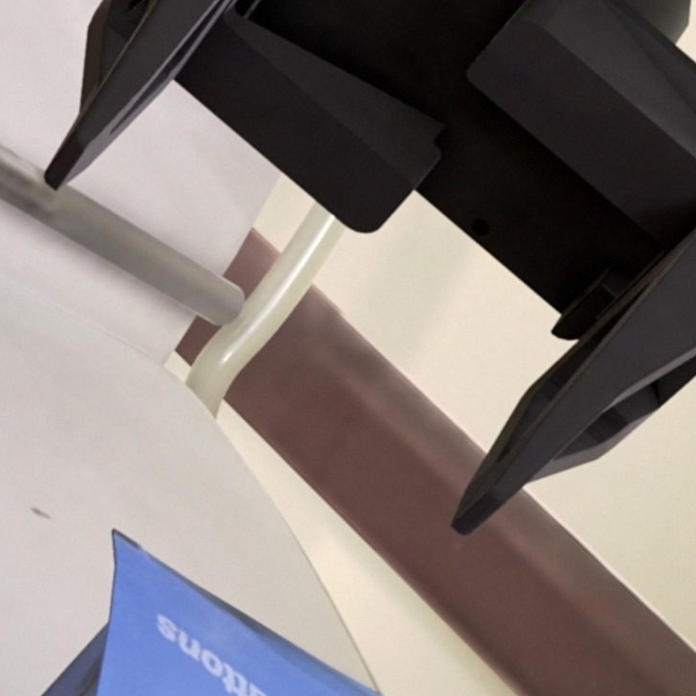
I need to know if the spot at [582, 320] is closer than 0.9 metres to the camera. Reply YES or NO.
YES
Where along the depth axis is the spot at [63, 288], counting from the camera, in m? Answer in a sentence.
The spot at [63, 288] sits 1.083 metres from the camera.
Report the depth value at the spot at [595, 447]. Use m. Answer in a sentence.
In camera coordinates, the spot at [595, 447] has a depth of 0.440 metres.
What's the depth to the spot at [296, 71], in m? Answer in a sentence.
In camera coordinates, the spot at [296, 71] has a depth of 0.449 metres.
Need depth of the spot at [396, 92] from the camera. Use m. Answer in a sentence.
The estimated depth of the spot at [396, 92] from the camera is 0.465 metres.
